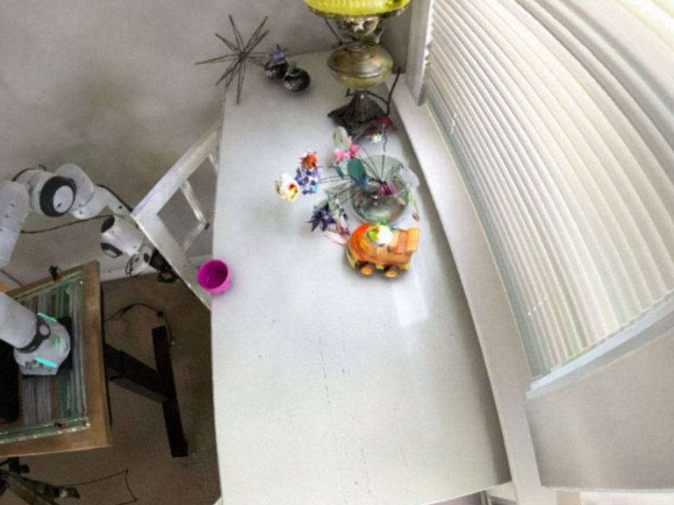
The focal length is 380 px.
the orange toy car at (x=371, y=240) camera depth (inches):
24
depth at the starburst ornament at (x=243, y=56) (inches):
34
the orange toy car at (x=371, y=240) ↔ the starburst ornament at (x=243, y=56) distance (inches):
24
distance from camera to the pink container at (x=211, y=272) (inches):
26
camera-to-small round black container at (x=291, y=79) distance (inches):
35
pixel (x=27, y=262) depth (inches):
64
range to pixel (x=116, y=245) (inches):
42
